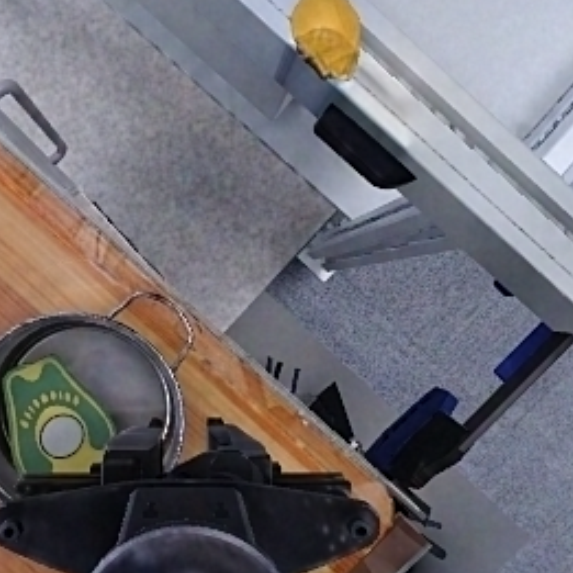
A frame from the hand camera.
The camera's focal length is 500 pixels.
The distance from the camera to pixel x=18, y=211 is 22.6 cm.
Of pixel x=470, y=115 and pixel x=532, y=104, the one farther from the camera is pixel x=532, y=104.
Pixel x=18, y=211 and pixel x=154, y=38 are 42.1 cm apart.
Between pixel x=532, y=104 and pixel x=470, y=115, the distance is 7.1 cm.
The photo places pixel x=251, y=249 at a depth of 78.2 cm.
